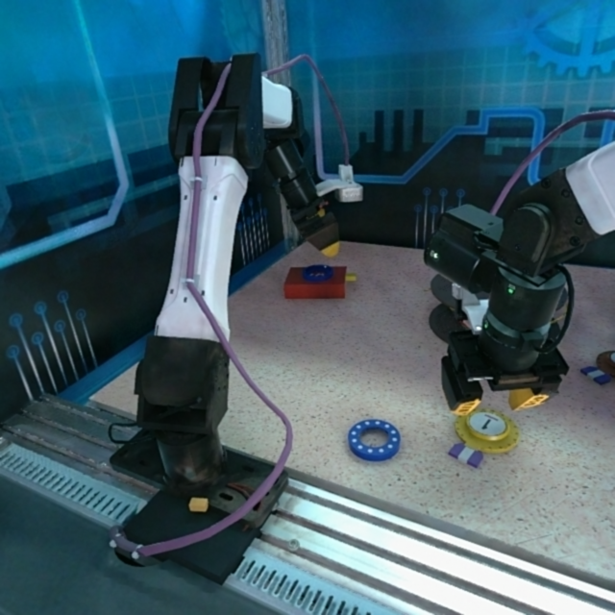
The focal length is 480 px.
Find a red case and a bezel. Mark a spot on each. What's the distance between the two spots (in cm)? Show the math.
Red case: pixel (296, 283), depth ≈ 91.4 cm
Bezel: pixel (315, 269), depth ≈ 96.4 cm
Gap in the image plane ≈ 4.8 cm
Depth gap = 96.4 − 91.4 = 5.0 cm
Distance = √(gap in the image plane² + depth gap²) = √(4.8² + 5.0²) = 6.9 cm
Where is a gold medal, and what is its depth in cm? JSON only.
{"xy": [462, 430], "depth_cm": 57.1}
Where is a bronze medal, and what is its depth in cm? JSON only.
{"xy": [602, 378], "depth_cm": 64.0}
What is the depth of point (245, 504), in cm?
42.0
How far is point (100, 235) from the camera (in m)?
0.743
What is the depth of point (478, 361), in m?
0.487
